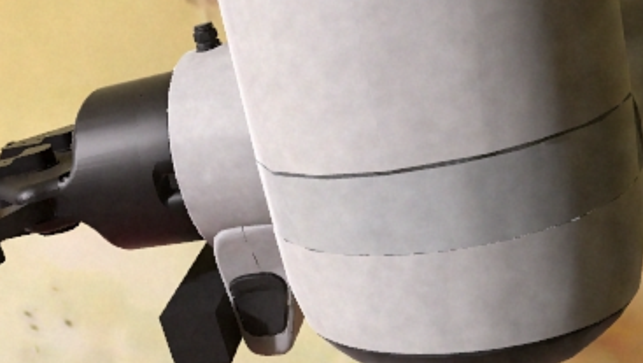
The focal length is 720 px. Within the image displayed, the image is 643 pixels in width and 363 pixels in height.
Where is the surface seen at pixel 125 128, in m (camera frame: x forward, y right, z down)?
(0.278, -0.078, -0.021)

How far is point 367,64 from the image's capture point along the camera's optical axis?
0.15m

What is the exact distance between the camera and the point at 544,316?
6.49 inches

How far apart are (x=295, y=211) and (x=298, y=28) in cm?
4.6

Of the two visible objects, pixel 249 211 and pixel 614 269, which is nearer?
pixel 614 269

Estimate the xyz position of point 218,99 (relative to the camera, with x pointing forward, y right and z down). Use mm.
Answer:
(263, -38, -30)

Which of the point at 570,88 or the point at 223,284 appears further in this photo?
the point at 223,284

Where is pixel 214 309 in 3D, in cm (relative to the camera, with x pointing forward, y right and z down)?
(28.7, -4.3, 5.1)

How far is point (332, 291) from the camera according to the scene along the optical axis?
6.96 inches

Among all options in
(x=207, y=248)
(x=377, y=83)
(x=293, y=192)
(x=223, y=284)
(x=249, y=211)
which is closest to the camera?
(x=377, y=83)

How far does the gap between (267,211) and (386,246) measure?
11.1 cm

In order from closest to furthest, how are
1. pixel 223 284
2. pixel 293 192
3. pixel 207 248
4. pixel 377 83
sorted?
1. pixel 377 83
2. pixel 293 192
3. pixel 223 284
4. pixel 207 248

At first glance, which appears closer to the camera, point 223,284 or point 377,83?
point 377,83

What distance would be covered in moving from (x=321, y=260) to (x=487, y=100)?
0.05 m

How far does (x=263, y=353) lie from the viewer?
0.31 metres

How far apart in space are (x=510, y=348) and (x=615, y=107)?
0.192ft

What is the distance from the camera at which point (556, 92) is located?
155 mm

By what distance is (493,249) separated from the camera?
6.26 inches

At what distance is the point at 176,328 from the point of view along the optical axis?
29.2 cm

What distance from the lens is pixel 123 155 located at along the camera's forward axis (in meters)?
0.28

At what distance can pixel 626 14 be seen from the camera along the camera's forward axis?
0.24m

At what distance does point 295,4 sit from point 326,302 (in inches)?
2.88
